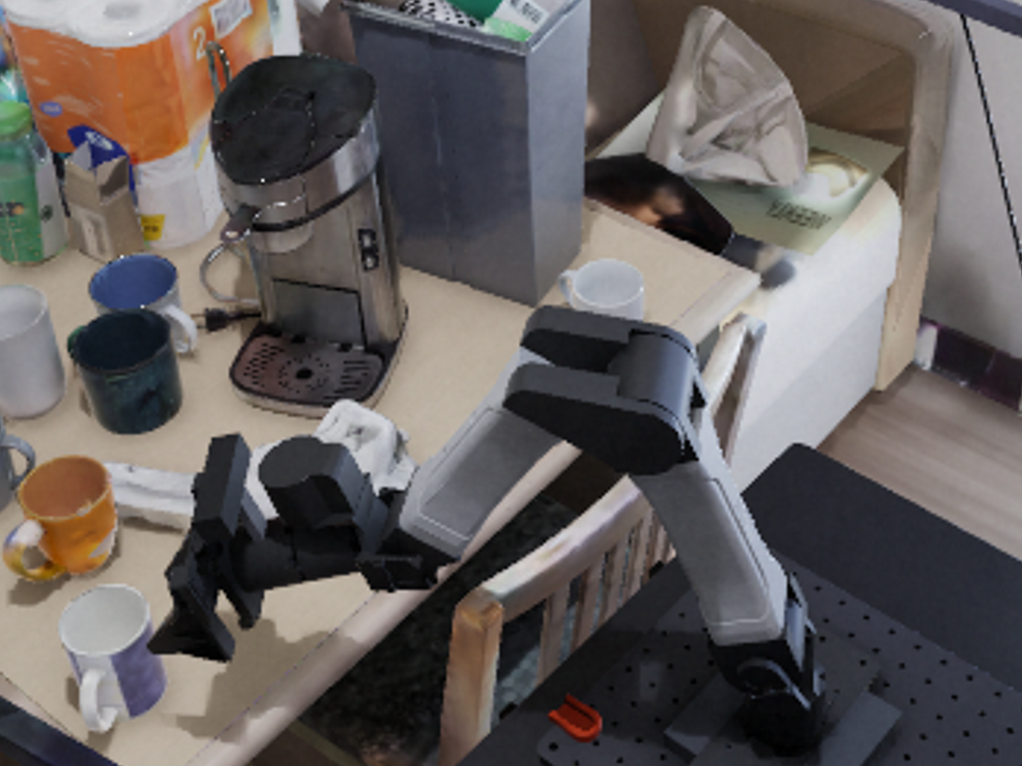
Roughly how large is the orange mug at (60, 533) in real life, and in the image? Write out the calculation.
Physical size ≈ 11.0 cm
Edge pixels: (60, 458), (60, 575)
Apparent size = 575 − 458 = 117 px
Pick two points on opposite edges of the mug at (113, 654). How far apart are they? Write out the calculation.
Physical size ≈ 11.9 cm
Edge pixels: (94, 587), (132, 718)
Apparent size = √((132 − 94)² + (718 − 587)²) = 136 px
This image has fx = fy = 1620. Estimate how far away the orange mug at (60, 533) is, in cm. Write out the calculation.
Depth = focal length × physical size / apparent size = 1620 × 11.0 / 117 = 152.3 cm
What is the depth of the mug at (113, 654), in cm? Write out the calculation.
Depth = focal length × physical size / apparent size = 1620 × 11.9 / 136 = 141.8 cm
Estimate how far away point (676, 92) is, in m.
2.447
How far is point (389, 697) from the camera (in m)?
1.791
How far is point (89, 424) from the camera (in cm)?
172.0
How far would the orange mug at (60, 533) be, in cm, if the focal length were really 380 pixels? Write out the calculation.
Depth = focal length × physical size / apparent size = 380 × 11.0 / 117 = 35.7 cm
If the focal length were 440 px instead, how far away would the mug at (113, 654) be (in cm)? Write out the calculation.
Depth = focal length × physical size / apparent size = 440 × 11.9 / 136 = 38.5 cm
